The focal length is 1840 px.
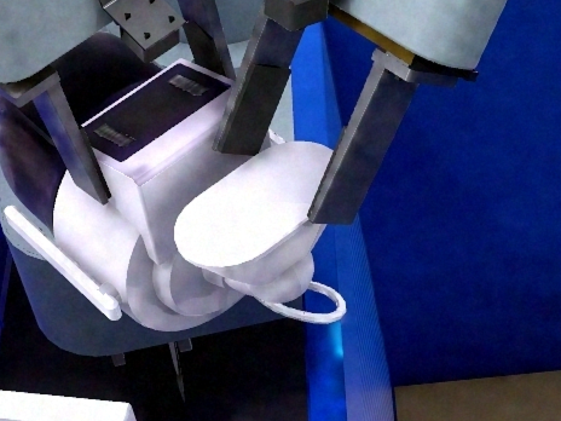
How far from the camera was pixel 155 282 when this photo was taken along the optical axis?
1.039 m

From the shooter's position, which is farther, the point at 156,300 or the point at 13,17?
the point at 156,300

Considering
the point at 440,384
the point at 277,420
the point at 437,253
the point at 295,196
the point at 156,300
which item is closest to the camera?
the point at 295,196

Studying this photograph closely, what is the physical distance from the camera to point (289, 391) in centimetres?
193.3

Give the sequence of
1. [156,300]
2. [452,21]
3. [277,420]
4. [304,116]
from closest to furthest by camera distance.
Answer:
[452,21] < [156,300] < [304,116] < [277,420]

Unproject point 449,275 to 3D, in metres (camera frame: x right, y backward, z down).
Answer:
(0.143, -1.567, 0.055)

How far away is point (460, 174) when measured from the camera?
4.844 feet

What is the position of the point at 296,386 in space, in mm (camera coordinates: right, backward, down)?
(17, -1936, 185)

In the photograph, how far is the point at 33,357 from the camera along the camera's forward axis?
2.008 metres

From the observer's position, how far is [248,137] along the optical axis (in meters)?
0.983

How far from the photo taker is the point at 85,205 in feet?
3.402

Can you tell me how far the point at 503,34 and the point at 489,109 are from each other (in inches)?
3.04

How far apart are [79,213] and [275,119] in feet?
2.233

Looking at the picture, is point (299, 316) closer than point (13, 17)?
No

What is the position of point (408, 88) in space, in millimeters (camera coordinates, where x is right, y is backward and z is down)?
(63, -916, -60)

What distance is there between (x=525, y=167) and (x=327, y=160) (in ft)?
1.713

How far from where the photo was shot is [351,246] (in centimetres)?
136.2

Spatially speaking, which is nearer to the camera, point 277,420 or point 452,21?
point 452,21

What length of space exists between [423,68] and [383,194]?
0.598m

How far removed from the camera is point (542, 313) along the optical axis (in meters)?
1.608

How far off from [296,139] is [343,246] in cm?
8.2

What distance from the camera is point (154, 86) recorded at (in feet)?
3.418

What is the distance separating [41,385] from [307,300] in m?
0.867
